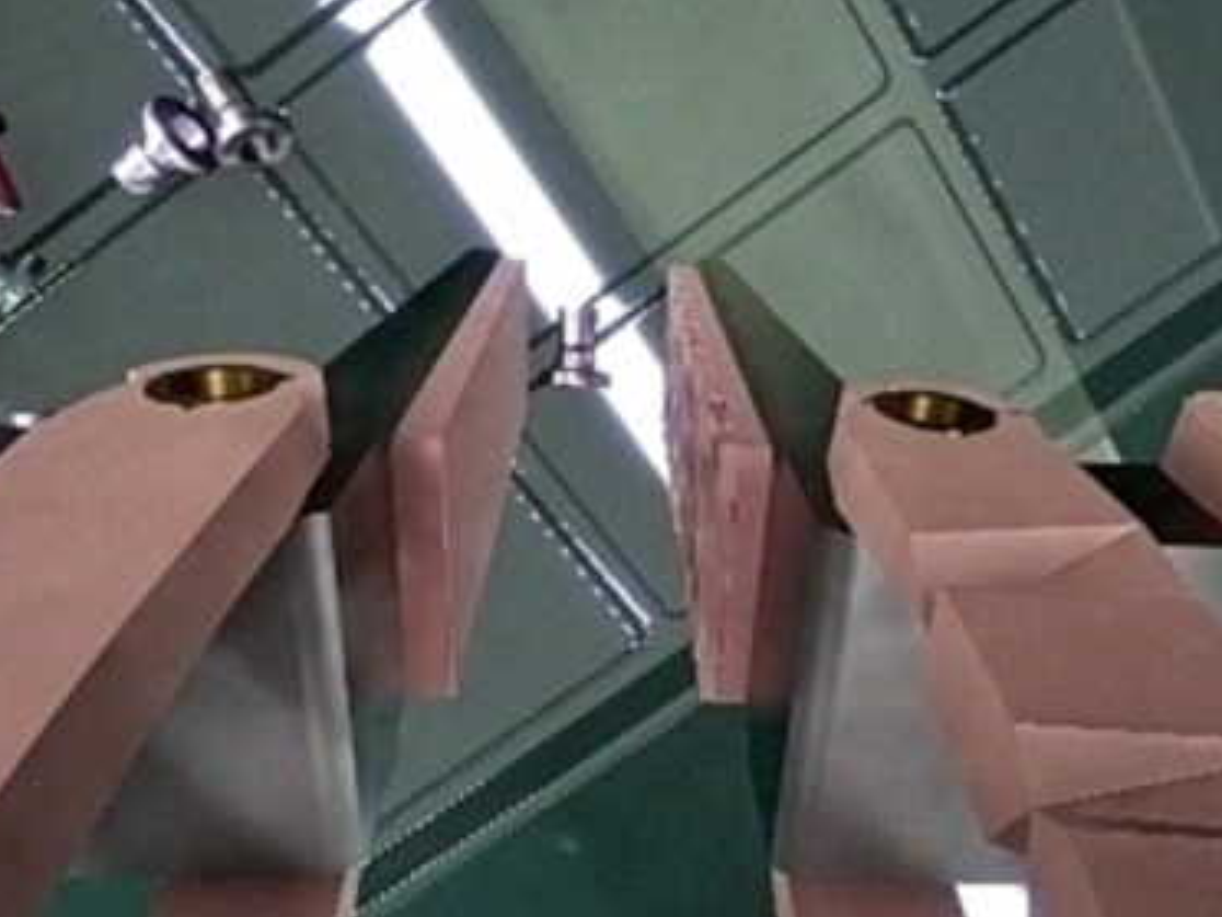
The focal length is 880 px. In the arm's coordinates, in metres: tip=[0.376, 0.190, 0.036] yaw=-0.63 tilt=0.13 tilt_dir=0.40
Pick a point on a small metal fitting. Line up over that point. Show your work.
Small metal fitting: at (583, 359)
Where the gripper would land: (593, 333)
Gap right in the picture ≈ -0.002 m
Gap up in the picture ≈ -0.003 m
Picture right, in the arm's axes = (cos(yaw), sin(yaw)) = (cos(-0.63), sin(-0.63)) = (0.808, -0.589)
Picture up, in the arm's axes = (-sin(yaw), cos(yaw)) = (0.589, 0.808)
Move = gap right × picture right + gap up × picture up = -0.002 × (0.808, -0.589) + (-0.003) × (0.589, 0.808) = (-0.003, -0.001) m
Target = tip + move = (0.376, 0.190) + (-0.003, -0.001) = (0.373, 0.189) m
Distance to move = √((-0.003)² + (-0.001)²) = 0.003 m
Lined up before moving (within 0.02 m)? 0.003 < 0.02, so yes
